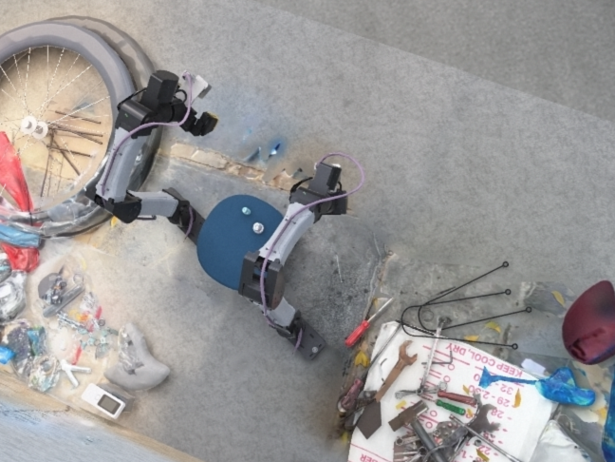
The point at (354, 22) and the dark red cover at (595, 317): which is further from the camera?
The point at (354, 22).
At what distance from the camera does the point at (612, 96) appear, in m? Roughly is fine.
2.3 m.
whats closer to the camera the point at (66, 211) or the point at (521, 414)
The point at (521, 414).
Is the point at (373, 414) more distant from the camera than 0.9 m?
Yes.
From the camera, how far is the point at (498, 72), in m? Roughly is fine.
2.4 m.
